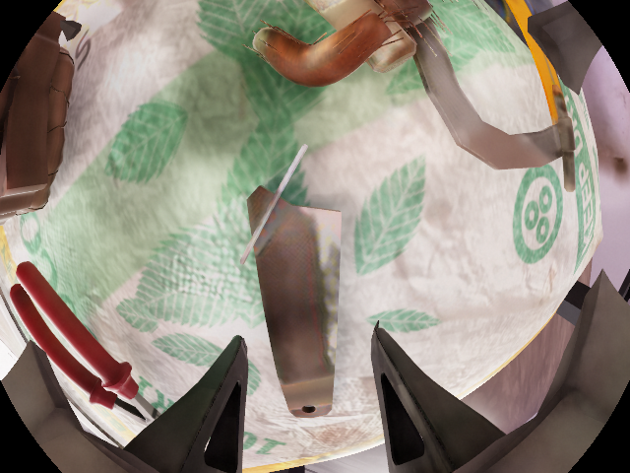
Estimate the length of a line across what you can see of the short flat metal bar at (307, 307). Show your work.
Physical size ~ 3.4 cm
Endpoints: (262, 306), (338, 308)
Size in the image = sqrt((338 - 262)**2 + (308 - 306)**2) = 76 px
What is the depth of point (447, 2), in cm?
7.0
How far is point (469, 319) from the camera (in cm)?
11.3
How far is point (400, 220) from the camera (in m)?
0.10
